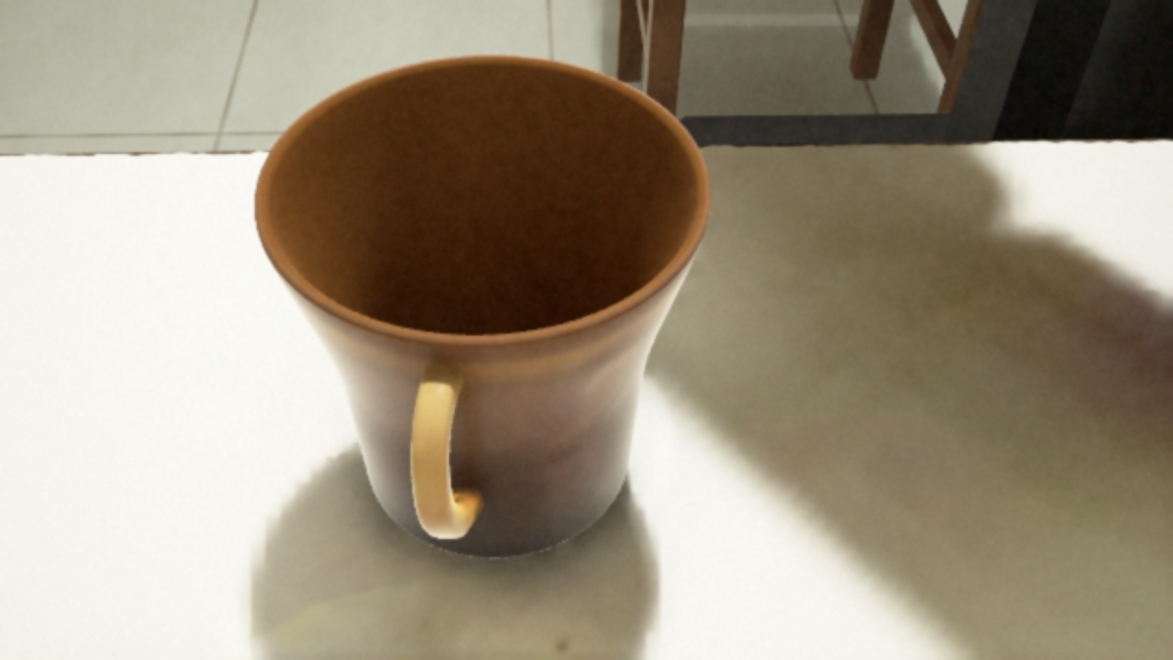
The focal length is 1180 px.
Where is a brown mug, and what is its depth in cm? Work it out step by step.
Location: (415, 268)
Endpoints: (419, 62), (616, 494)
Apparent size = sqrt((616 - 419)**2 + (494 - 62)**2) = 475 px
Real size ~ 10.8 cm
Distance = focal length * real size / apparent size = 1180 * 10.8 / 475 = 26.8 cm
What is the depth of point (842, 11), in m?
1.858
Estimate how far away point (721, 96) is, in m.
1.691
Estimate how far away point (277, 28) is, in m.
1.791
